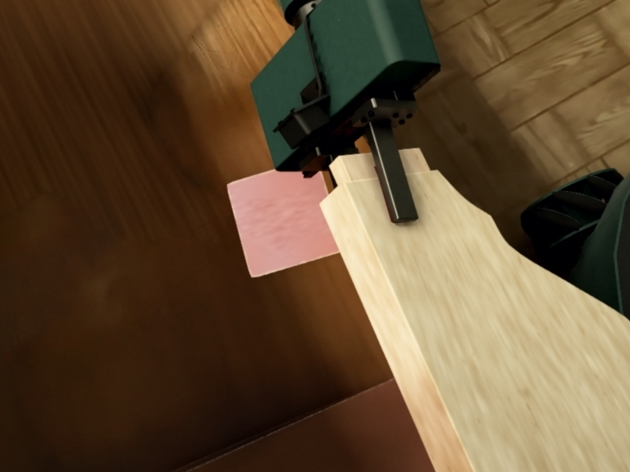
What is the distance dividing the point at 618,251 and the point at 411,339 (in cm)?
43.5

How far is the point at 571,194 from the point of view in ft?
3.069

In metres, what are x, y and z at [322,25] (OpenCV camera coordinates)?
(0.005, -0.140, 0.499)

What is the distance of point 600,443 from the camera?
0.480 metres

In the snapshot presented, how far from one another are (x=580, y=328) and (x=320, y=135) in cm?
22.3

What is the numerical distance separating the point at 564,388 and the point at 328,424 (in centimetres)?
20.8

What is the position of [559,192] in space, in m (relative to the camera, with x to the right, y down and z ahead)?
(0.302, -0.053, 0.941)

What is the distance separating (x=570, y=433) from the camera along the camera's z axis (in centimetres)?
47.1

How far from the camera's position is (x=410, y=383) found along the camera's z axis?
0.448 m

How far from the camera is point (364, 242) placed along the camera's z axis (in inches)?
18.23

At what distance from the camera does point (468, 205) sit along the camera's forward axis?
523mm

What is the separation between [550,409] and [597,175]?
553 millimetres

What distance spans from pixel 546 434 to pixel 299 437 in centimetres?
22.6

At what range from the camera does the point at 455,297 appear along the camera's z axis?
1.557 ft

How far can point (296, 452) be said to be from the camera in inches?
24.28

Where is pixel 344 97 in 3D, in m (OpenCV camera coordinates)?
(0.019, -0.090, 0.486)

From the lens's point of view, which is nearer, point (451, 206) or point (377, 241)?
point (377, 241)

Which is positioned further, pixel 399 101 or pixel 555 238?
pixel 555 238

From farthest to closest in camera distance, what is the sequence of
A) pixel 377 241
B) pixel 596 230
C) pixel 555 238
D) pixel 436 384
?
pixel 555 238 → pixel 596 230 → pixel 377 241 → pixel 436 384

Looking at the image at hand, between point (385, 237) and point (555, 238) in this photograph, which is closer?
point (385, 237)

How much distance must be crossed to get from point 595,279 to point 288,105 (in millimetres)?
481

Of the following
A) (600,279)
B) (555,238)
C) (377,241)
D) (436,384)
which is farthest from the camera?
(555,238)

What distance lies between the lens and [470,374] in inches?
17.74
